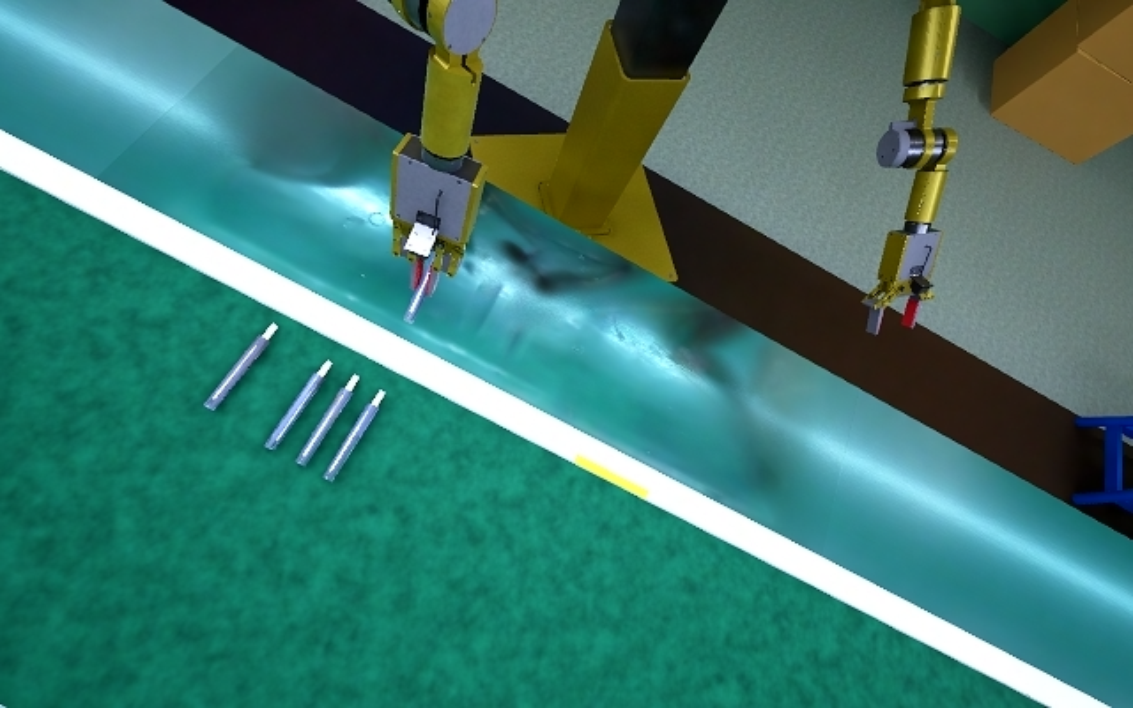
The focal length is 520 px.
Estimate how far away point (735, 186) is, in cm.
199.8
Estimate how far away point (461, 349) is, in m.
0.770
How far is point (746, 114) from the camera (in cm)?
213.3
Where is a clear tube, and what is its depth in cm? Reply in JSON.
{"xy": [317, 381], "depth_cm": 69.7}
